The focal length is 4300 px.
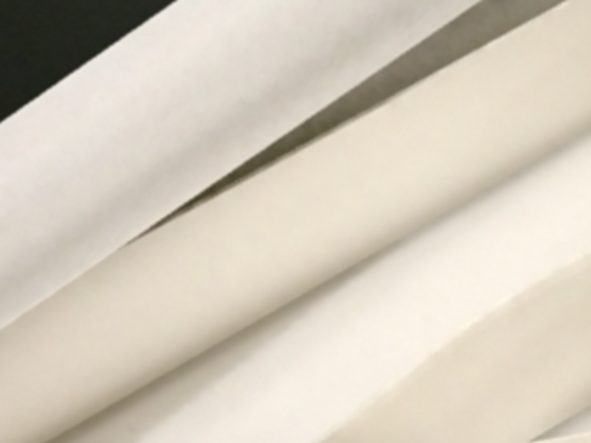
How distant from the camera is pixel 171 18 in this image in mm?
894

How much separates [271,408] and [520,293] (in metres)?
0.064

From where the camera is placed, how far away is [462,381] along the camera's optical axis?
850mm

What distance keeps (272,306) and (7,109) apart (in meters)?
0.130

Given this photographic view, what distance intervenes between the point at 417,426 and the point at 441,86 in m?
0.134

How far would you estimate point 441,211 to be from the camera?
96.9 cm

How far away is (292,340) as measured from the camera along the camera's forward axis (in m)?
0.917

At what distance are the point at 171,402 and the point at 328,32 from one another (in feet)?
0.282

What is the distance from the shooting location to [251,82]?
88.9cm

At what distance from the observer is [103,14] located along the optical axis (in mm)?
1080

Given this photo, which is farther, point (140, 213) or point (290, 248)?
point (290, 248)

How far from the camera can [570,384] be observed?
883 mm

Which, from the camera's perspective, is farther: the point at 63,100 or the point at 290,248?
the point at 290,248

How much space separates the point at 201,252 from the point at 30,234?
76mm

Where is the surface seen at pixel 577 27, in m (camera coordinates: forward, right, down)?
(0.990, 0.065, -0.045)

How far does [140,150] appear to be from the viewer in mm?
860

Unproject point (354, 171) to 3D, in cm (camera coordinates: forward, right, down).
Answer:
(93.6, 1.3, -1.1)

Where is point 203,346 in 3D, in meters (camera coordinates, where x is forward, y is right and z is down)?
(0.912, -0.020, 0.026)

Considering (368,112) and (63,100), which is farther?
(368,112)

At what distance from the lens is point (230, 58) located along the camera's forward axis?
0.887 m
